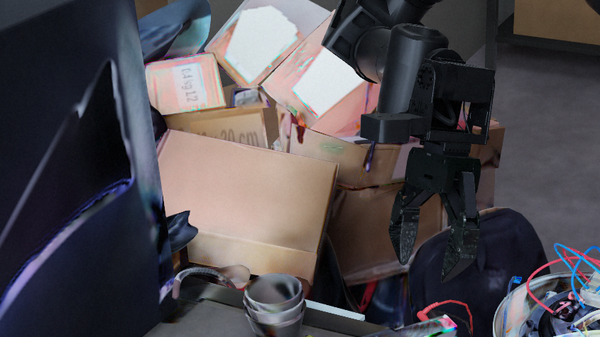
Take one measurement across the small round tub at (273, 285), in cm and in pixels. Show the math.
True size ≈ 8.2 cm
Edge pixels: (244, 292), (300, 292)
Size in pixels = 300 - 244 = 56 px
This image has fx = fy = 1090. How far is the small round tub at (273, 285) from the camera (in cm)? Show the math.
Distance = focal length × true size / size in pixels = 1090 × 8.2 / 56 = 159.6 cm
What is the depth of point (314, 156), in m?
2.062
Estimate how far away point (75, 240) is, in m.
1.423
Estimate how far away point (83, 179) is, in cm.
140.8
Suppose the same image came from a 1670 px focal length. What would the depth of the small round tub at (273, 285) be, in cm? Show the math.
Distance = focal length × true size / size in pixels = 1670 × 8.2 / 56 = 244.5 cm
